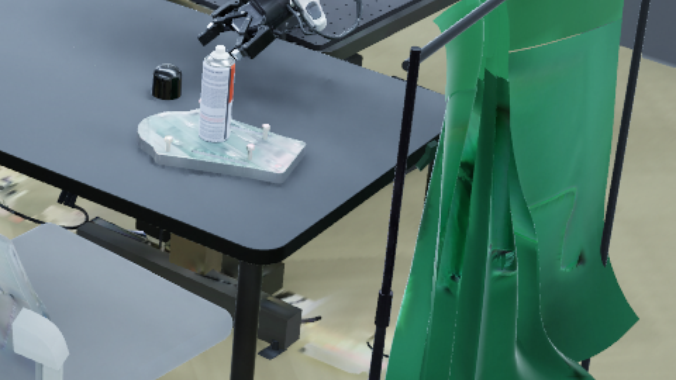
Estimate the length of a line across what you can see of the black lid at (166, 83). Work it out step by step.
True size: about 6.3 cm
Opposite edges: (166, 63), (166, 99)
Size in the image = 99 - 63 = 36 px
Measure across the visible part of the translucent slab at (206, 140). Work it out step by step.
True size: about 28.0 cm
Opposite edges: (138, 130), (302, 156)
Size in the image = sqrt((302 - 138)^2 + (156 - 130)^2) = 166 px
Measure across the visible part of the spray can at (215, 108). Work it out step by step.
True size: about 17.1 cm
Opposite edges: (213, 143), (220, 45)
Size in the image = sqrt((220 - 213)^2 + (143 - 45)^2) = 98 px
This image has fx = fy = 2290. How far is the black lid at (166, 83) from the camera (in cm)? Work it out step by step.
Distance = focal length * true size / size in the image = 2290 * 6.3 / 36 = 400.8 cm
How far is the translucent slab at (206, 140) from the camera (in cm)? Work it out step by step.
Distance = focal length * true size / size in the image = 2290 * 28.0 / 166 = 386.3 cm
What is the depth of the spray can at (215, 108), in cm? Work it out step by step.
Distance = focal length * true size / size in the image = 2290 * 17.1 / 98 = 399.6 cm
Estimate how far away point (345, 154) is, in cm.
387.2
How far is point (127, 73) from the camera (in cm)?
409.0
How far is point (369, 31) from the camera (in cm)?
435.0
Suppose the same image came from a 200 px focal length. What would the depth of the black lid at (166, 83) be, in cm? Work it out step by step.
Distance = focal length * true size / size in the image = 200 * 6.3 / 36 = 35.0 cm
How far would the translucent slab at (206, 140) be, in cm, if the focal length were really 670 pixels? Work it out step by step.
Distance = focal length * true size / size in the image = 670 * 28.0 / 166 = 113.0 cm
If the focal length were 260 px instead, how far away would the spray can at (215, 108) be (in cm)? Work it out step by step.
Distance = focal length * true size / size in the image = 260 * 17.1 / 98 = 45.4 cm
